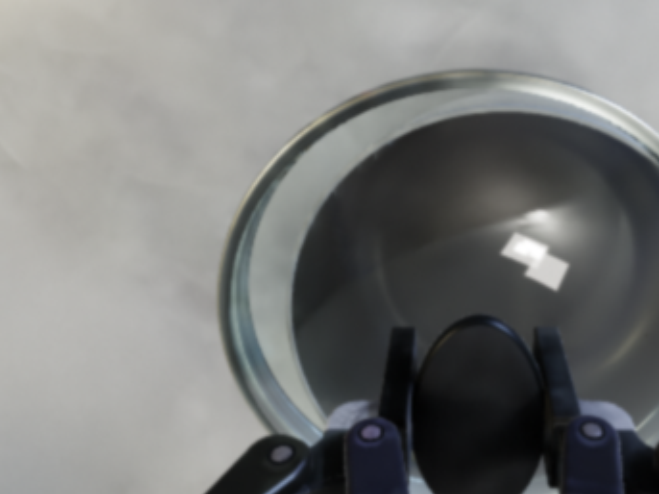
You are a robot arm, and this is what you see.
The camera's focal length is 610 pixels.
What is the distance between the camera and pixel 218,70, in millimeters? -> Approximately 301 millimeters.
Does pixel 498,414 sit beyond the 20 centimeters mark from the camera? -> No.
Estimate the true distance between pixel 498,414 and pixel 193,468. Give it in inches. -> approx 10.8 inches
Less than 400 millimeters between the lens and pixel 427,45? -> Yes.
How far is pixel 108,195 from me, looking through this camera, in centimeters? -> It's about 34.2 centimeters away.
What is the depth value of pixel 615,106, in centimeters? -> About 15.5 centimeters.
